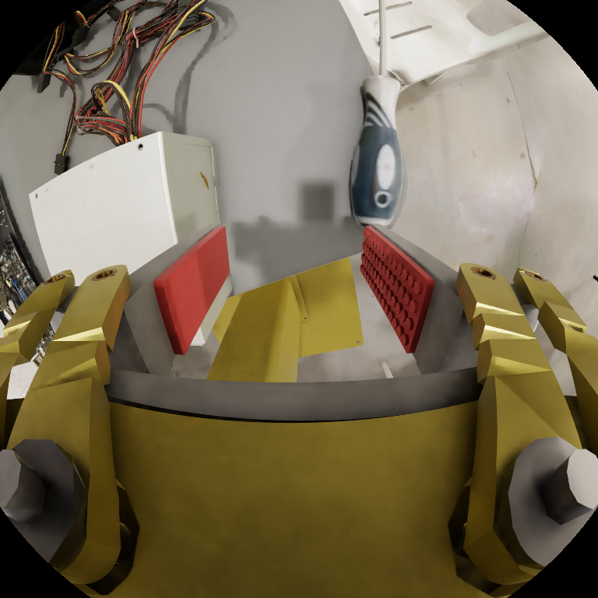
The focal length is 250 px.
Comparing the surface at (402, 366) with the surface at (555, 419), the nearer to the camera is the surface at (555, 419).
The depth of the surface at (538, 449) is 9 mm.
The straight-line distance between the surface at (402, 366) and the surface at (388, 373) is 170 mm.
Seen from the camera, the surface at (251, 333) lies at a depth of 511 mm.
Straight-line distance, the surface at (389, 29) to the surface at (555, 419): 643 mm.
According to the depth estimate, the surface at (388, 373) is 1180 mm from the camera.
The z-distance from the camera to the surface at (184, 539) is 10 mm.
